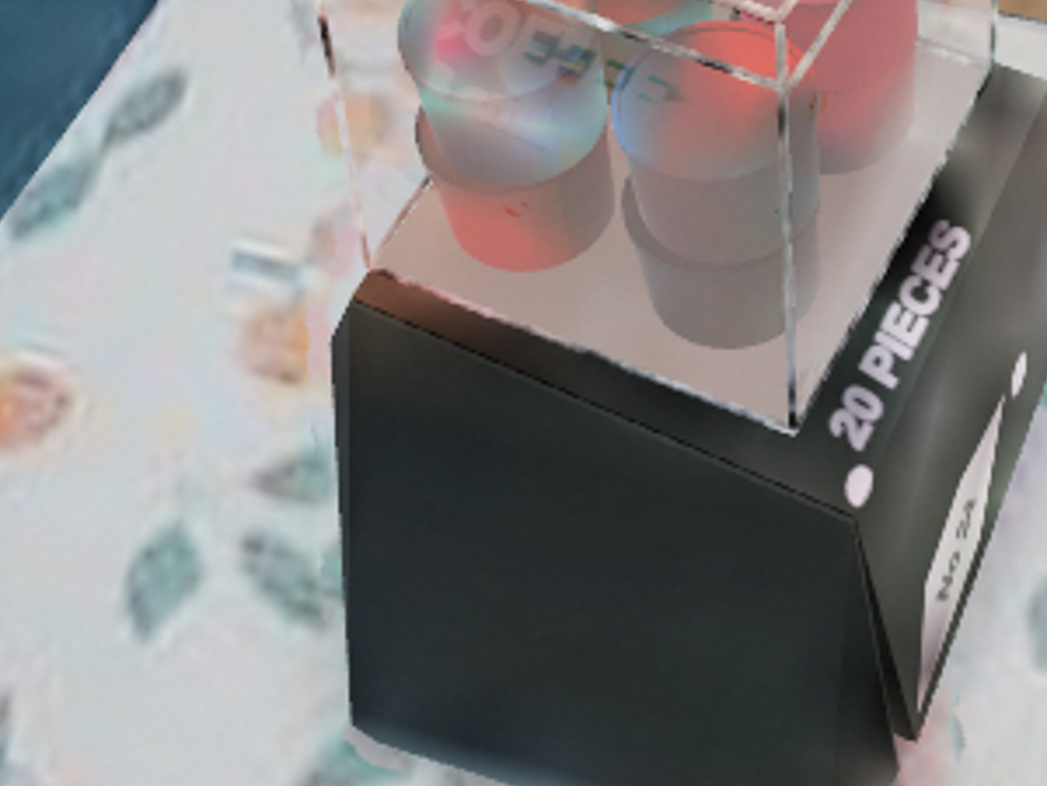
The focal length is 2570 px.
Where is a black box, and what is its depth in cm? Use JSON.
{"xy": [800, 602], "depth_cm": 45.7}
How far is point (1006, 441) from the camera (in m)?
0.526
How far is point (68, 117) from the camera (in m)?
0.616
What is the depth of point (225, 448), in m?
0.554
